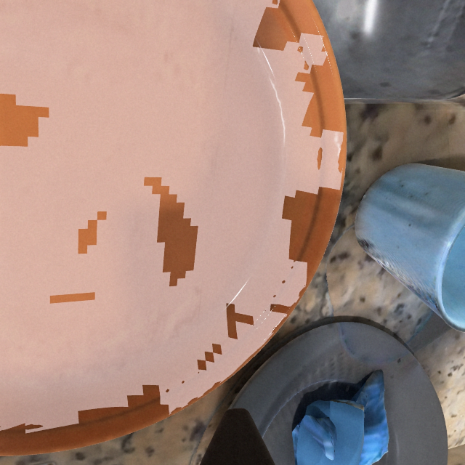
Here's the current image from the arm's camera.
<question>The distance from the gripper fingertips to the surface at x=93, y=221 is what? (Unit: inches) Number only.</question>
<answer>5.5</answer>
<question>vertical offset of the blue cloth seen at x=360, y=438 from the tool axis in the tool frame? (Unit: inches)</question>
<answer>down by 5.8</answer>
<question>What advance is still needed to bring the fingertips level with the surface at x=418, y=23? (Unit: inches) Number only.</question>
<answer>13.5</answer>
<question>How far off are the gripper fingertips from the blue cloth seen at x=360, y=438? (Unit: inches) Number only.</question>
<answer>8.6</answer>
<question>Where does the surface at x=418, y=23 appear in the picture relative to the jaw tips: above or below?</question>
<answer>above</answer>
